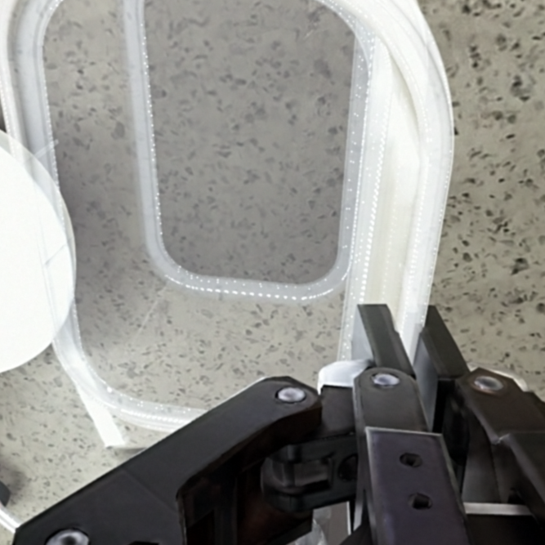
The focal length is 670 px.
Prompt: The spot at pixel <364, 385> — depth? Tell me briefly.
Response: Approximately 123 mm.

Prompt: Compared with the spot at pixel <520, 82>, is the spot at pixel <113, 522> closer to the camera? Write 1 for yes and 0 for no.
Response: 1

Prompt: Range to the spot at pixel <514, 151>? Tell me briefly.
Response: Approximately 276 mm.

Prompt: I need to know: is the spot at pixel <543, 134> over 400 mm from the camera? Write 1 for yes and 0 for no.
Response: 0

Prompt: Which lies at a shorter distance from the camera: the spot at pixel <341, 492> or the spot at pixel <453, 324>? Answer in a sentence.
Response: The spot at pixel <341, 492> is closest.

